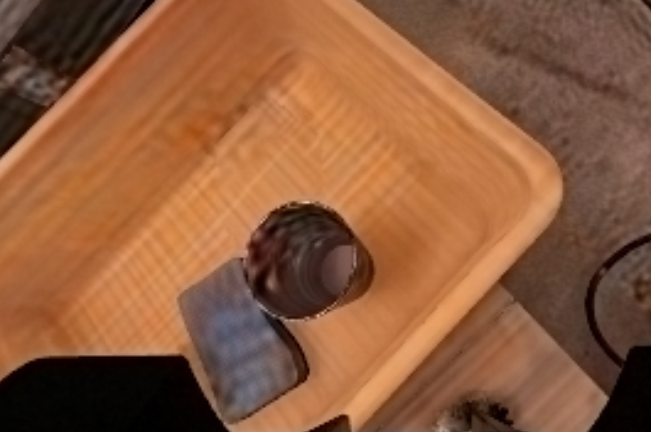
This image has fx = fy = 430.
<question>How far must the end effector move forward until its tips are level with the dark cup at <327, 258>?
(A) 15 centimetres
(B) 21 centimetres</question>
<answer>(B) 21 centimetres</answer>
<question>Before grasping the dark cup, should you move the gripper right?
(A) Yes
(B) No</question>
<answer>(B) No</answer>
<question>For alignment with the point at <490, 342>, what lateral step should the arm take?
(A) right 7 centimetres
(B) left 7 centimetres</question>
<answer>(A) right 7 centimetres</answer>
<question>What forward distance along the gripper's axis separates the fingertips from the point at <522, 143>?
(A) 12 centimetres
(B) 7 centimetres</question>
<answer>(A) 12 centimetres</answer>
<question>how far to strafe and how far to raise or lower to aim at the point at <354, 30>
(A) right 3 centimetres, then up 12 centimetres
(B) left 3 centimetres, then down 12 centimetres
(C) left 3 centimetres, then up 12 centimetres
(D) right 3 centimetres, then down 12 centimetres</question>
<answer>(C) left 3 centimetres, then up 12 centimetres</answer>
<question>Before grasping the point at <522, 143>, what lateral and vertical alignment move is needed?
(A) left 6 centimetres, then up 7 centimetres
(B) left 6 centimetres, then down 7 centimetres
(C) right 6 centimetres, then up 7 centimetres
(D) right 6 centimetres, then down 7 centimetres</question>
<answer>(C) right 6 centimetres, then up 7 centimetres</answer>
